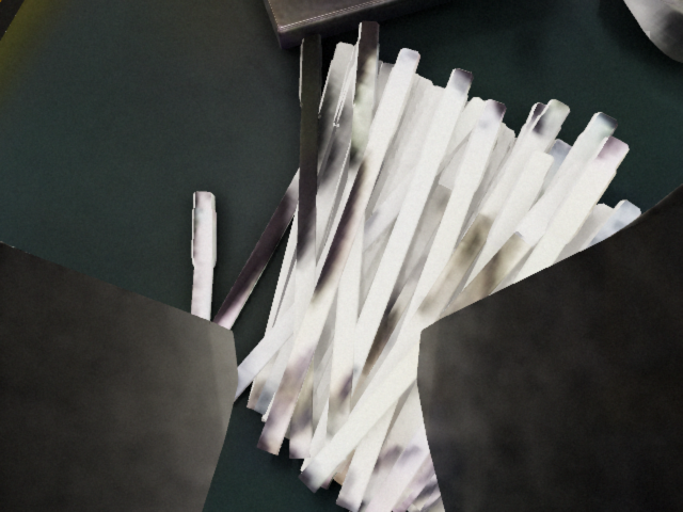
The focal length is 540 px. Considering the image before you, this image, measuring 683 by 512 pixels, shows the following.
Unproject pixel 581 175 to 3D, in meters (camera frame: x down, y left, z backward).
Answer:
(-0.031, -0.092, -0.207)

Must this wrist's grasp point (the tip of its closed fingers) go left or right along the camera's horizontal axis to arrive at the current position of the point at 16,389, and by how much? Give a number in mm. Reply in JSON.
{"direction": "left", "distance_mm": 19}

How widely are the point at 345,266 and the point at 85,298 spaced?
18.8 centimetres

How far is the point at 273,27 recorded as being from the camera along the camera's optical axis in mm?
295

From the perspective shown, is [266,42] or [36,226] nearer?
[36,226]

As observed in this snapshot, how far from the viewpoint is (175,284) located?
0.259 meters

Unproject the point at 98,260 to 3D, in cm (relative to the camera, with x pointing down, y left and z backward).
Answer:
(0.2, 11.7, -26.2)

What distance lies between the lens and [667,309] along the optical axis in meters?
0.027

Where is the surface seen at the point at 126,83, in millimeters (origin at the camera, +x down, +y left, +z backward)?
(-93, 115, -291)

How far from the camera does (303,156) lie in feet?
0.869

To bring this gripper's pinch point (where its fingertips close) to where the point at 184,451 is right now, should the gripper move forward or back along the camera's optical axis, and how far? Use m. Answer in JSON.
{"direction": "back", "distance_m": 0.029}

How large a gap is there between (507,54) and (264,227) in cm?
16.3

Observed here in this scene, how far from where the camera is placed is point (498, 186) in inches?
9.04

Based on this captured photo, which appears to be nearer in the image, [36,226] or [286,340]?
[286,340]

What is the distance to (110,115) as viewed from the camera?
0.937 feet

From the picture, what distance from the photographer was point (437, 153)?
235 millimetres

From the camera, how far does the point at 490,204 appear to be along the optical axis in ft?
0.748

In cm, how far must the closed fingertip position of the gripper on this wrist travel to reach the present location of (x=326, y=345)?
14.3

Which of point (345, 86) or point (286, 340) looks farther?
point (345, 86)

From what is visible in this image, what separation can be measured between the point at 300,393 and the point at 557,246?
0.117 meters

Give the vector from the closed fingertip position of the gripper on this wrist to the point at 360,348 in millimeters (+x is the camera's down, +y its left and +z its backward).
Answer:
(20, -10, -124)

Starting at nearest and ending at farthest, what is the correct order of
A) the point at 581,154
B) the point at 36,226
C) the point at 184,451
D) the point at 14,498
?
the point at 14,498 < the point at 184,451 < the point at 581,154 < the point at 36,226

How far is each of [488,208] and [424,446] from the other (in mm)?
101

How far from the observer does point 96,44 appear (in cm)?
29.8

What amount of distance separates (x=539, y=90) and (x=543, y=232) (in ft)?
0.376

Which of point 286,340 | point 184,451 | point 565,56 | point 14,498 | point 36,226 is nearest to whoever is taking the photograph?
point 14,498

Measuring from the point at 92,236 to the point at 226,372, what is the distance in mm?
207
